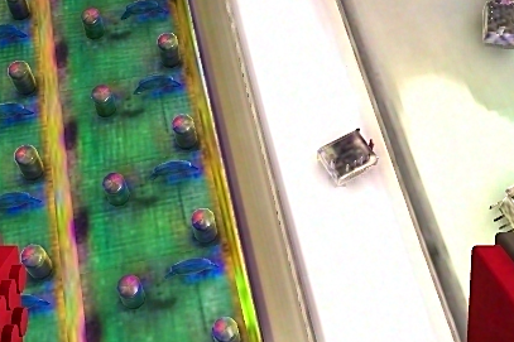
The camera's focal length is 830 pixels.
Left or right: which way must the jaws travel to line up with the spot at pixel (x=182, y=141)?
Left
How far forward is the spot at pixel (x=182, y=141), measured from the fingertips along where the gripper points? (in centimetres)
Roughly 15 centimeters
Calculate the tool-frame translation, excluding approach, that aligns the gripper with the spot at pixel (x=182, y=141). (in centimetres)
Left 2 centimeters, down 2 centimeters
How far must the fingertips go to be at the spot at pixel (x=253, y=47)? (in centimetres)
Roughly 17 centimeters
